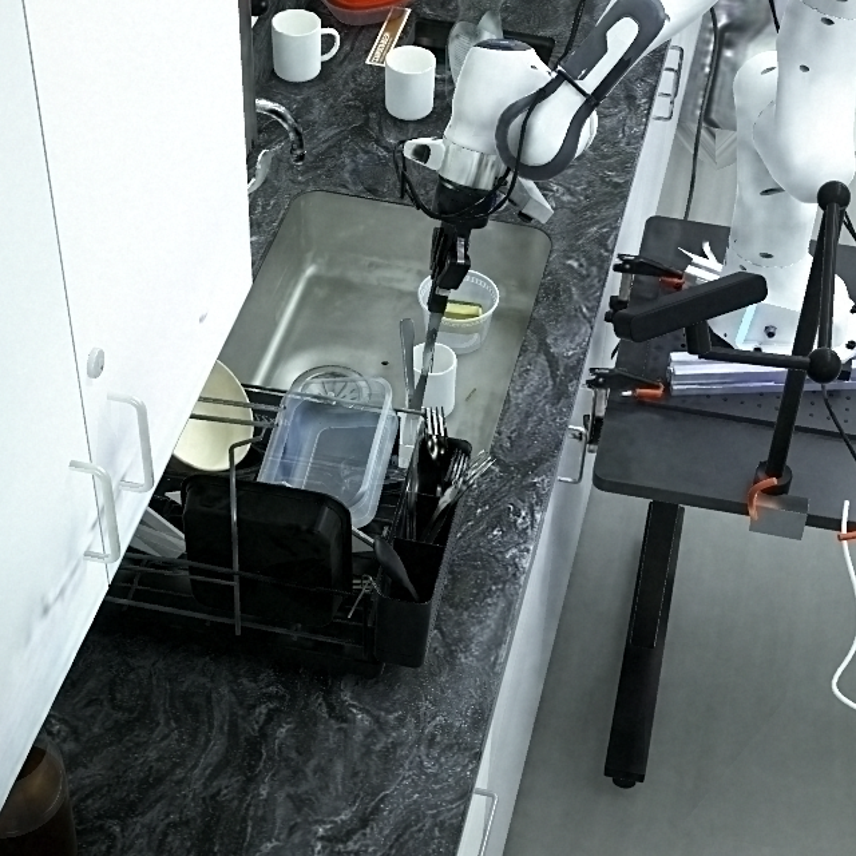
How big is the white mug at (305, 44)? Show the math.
Physical span ≈ 11.1 cm
Endpoints: (305, 10), (305, 81)
Span in the image = 81 − 10 = 71 px
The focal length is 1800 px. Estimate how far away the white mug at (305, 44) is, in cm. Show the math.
Distance from the camera = focal length × physical span ÷ span in the image = 1800 × 11.1 ÷ 71 = 281.4 cm
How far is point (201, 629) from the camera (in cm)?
203.3
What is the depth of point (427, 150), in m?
2.26
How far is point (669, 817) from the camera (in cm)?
293.0
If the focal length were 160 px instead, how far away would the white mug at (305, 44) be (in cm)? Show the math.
Distance from the camera = focal length × physical span ÷ span in the image = 160 × 11.1 ÷ 71 = 25.0 cm
